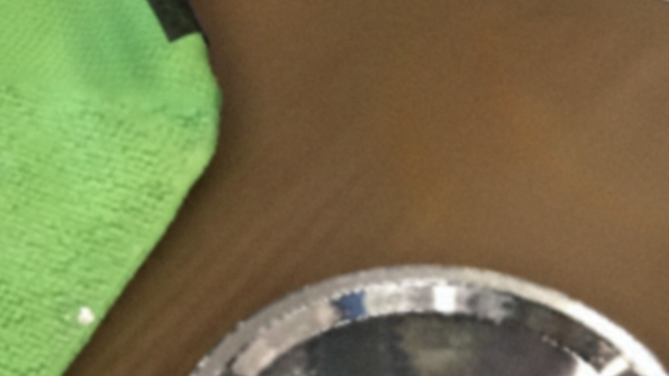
How far away from the viewer does pixel column 158, row 104 sit?
[A] 56.3 cm
[B] 27.3 cm
Answer:
[A] 56.3 cm
Tell me the distance between the camera and pixel column 254, row 16.
[A] 37.5 cm
[B] 59.4 cm
Answer:
[B] 59.4 cm
What distance is pixel column 67, row 35 from the camera at?
[A] 58.4 cm
[B] 125.1 cm
Answer:
[A] 58.4 cm
Give me the range from the camera to pixel column 609, row 52.
[A] 429.4 cm
[B] 58.8 cm
[C] 221.3 cm
[D] 114.0 cm
Answer:
[B] 58.8 cm
Find the distance between pixel column 609, row 52 and pixel column 603, row 222.
[A] 7.3 cm
[B] 5.0 cm
Answer:
[B] 5.0 cm
Determine whether pixel column 603, row 222 is positioned at a distance of less than 100 cm from the camera.
[A] No
[B] Yes
Answer:
[B] Yes
how far is it pixel column 216, row 172 to pixel column 29, row 5
[A] 6.2 cm
[B] 8.9 cm
[C] 3.1 cm
[D] 4.4 cm
Answer:
[A] 6.2 cm
